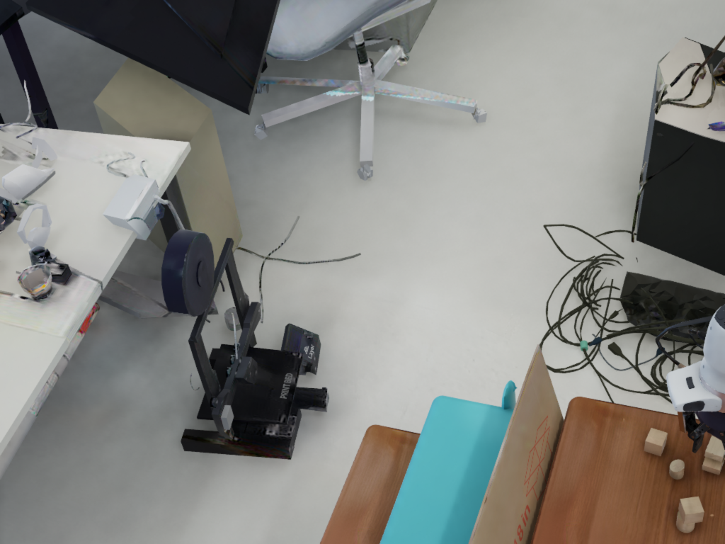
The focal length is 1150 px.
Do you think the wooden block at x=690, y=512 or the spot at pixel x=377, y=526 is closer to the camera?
the wooden block at x=690, y=512

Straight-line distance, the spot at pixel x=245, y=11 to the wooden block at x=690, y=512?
about 1.91 m

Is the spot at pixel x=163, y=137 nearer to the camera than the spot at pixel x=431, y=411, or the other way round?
the spot at pixel x=431, y=411

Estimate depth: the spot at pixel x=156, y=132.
about 3.19 m

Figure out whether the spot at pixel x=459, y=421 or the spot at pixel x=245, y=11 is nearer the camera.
the spot at pixel x=459, y=421

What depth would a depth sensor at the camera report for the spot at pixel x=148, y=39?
about 3.09 m

